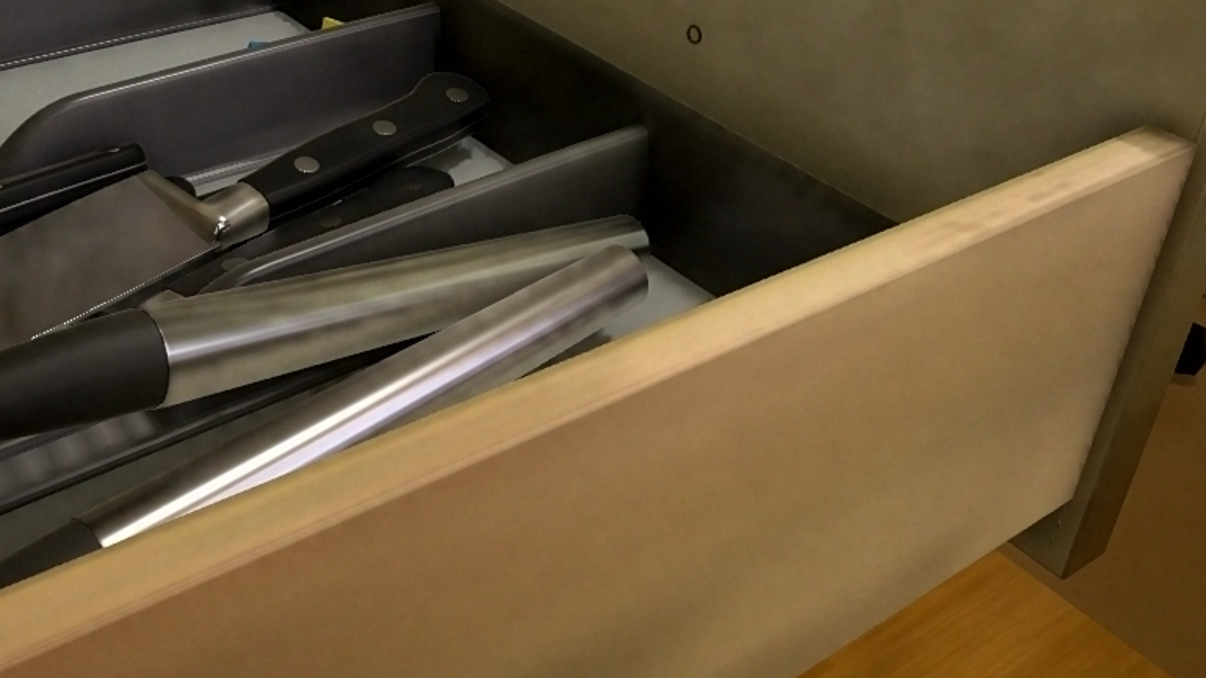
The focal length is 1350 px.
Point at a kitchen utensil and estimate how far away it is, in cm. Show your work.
Position in the image: (293, 328)
Edge pixels: (157, 304), (182, 402)
Size in pixels = √((182 - 157)² + (402 - 304)²) = 101 px
True size ≈ 2.1 cm
Distance = focal length × true size / size in pixels = 1350 × 2.1 / 101 = 28.1 cm
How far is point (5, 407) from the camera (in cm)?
26.5
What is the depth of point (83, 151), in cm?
40.6
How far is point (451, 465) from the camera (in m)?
0.188
